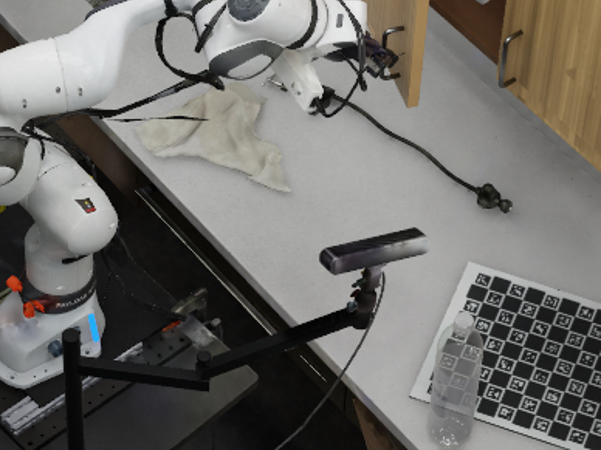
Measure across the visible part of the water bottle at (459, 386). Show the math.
Physical size ≈ 7.2 cm
Opposite edges: (432, 383), (478, 389)
Size in pixels = √((478 − 432)² + (389 − 383)²) = 46 px
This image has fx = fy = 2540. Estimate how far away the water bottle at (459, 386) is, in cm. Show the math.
Depth = focal length × physical size ÷ size in pixels = 2540 × 7.2 ÷ 46 = 397.6 cm
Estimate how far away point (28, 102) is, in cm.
363.1
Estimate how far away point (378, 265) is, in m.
3.827
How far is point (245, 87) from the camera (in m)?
4.591
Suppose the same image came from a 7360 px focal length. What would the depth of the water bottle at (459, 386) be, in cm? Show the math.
Depth = focal length × physical size ÷ size in pixels = 7360 × 7.2 ÷ 46 = 1152.0 cm
